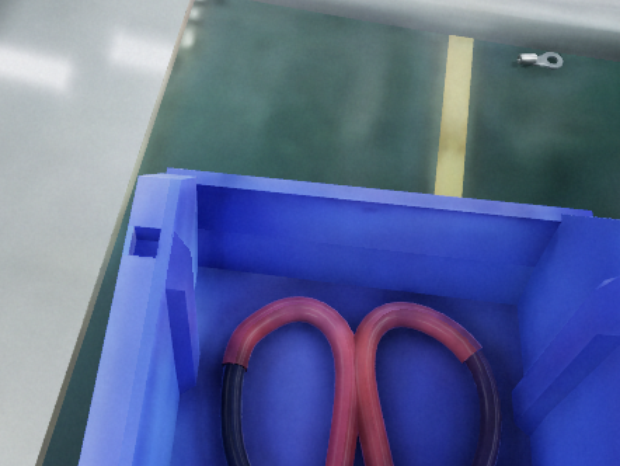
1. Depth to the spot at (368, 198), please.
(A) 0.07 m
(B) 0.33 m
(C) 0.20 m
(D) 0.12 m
(C)
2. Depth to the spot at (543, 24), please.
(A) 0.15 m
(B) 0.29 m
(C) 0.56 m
(B)
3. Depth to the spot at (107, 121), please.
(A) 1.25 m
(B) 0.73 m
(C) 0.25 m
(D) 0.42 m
(A)
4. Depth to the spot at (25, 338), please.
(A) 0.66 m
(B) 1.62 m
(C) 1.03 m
(C)
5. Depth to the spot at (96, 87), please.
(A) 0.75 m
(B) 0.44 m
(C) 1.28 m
(C)
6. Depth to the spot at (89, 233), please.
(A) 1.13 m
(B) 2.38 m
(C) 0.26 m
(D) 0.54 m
(A)
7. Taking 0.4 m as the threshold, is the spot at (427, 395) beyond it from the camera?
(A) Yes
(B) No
(B)
